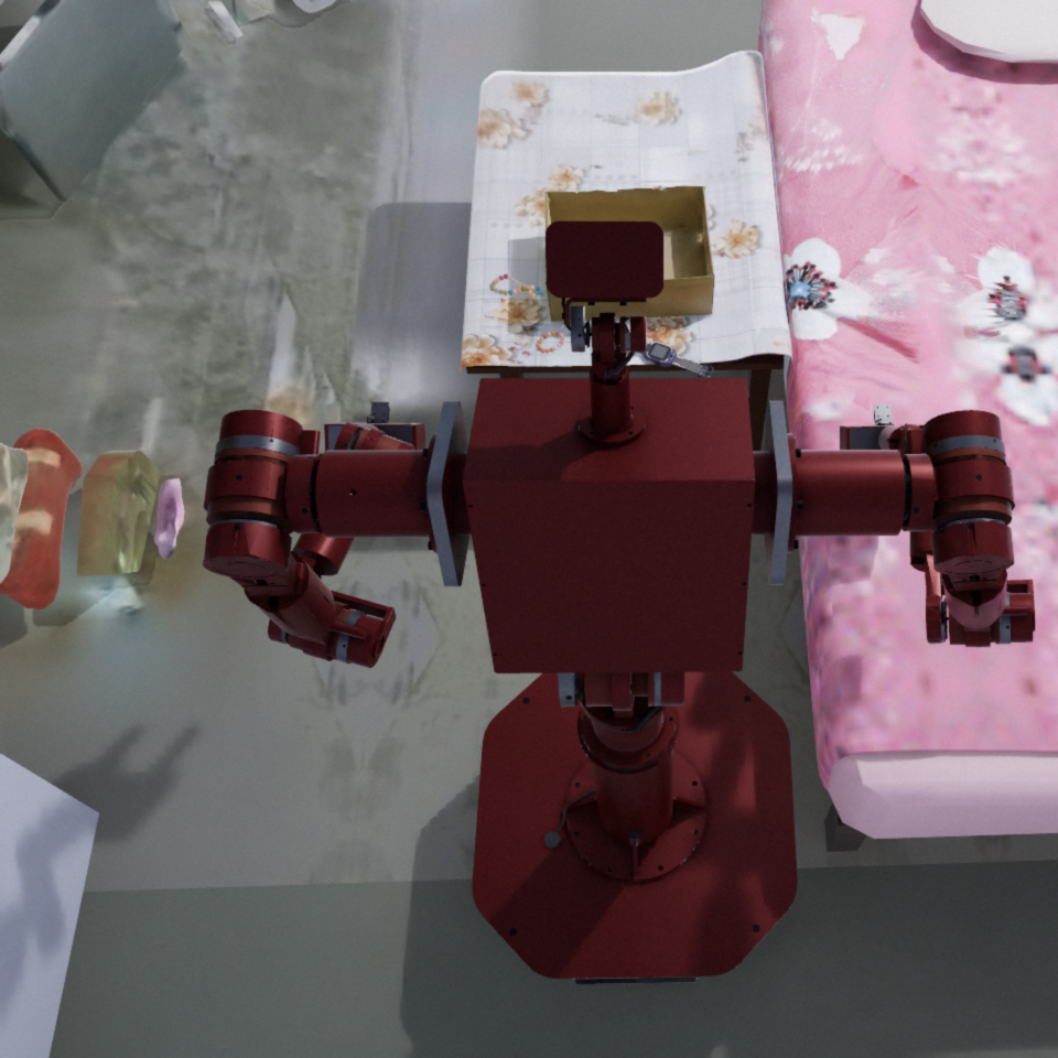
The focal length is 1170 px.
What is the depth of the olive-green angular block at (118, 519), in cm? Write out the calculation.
Actual size: about 27.0 cm
Edge pixels: (115, 574), (123, 450)
Apparent size = sqrt((123 - 115)^2 + (574 - 450)^2) = 124 px
Depth = focal length * actual size / apparent size = 1170 * 27.0 / 124 = 254.8 cm
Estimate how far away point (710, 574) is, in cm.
124.0
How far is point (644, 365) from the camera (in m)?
2.259
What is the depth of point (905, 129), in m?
2.530
